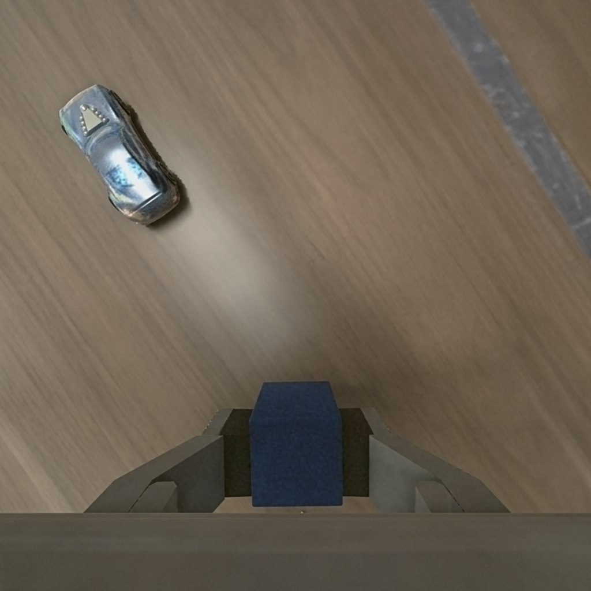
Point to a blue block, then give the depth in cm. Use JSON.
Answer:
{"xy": [311, 470], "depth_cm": 6.3}

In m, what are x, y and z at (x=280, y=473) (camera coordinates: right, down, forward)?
(-0.004, 0.048, 0.064)

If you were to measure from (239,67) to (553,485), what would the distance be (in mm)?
307

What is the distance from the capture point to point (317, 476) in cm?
6.3

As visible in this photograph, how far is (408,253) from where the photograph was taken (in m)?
0.136

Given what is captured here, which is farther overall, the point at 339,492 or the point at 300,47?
the point at 300,47

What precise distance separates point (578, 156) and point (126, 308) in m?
0.276

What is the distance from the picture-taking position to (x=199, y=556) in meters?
0.027

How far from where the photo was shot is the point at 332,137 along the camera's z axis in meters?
0.134

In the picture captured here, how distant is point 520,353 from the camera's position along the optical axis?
0.137 meters

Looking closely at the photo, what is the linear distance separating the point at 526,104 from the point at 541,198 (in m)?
0.053

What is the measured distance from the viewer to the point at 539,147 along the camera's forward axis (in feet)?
0.435

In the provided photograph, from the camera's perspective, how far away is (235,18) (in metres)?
0.133

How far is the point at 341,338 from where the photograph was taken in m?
0.139

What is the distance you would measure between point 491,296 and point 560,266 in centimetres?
4.2

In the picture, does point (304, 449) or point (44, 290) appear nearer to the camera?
point (304, 449)

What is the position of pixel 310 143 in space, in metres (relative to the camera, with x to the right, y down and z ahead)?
(0.008, -0.088, 0.135)

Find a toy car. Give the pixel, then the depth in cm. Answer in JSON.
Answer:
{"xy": [127, 169], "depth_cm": 11.7}

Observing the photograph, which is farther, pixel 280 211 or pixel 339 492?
pixel 280 211
